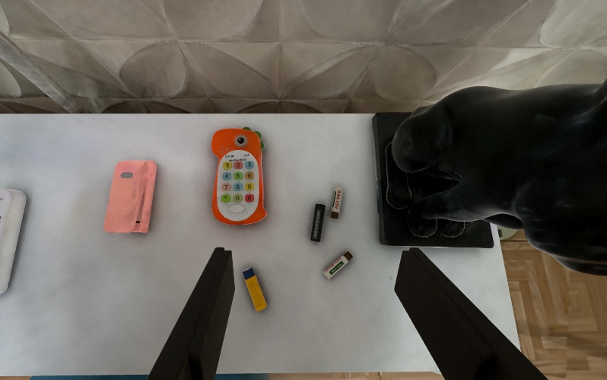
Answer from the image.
Find the distance between the black statue located at (585,179) and the camera. Reply in plain English.

Somewhere near 12.7 centimetres.

Estimate the camera's range to the black battery located at (316,237). Reply in plain English.

Depth: 30.1 centimetres.

If you stretched a string from the black battery located at (316,237) straight to the black statue located at (585,179), how long would it be? Reply in plain English.

Roughly 22.3 centimetres.

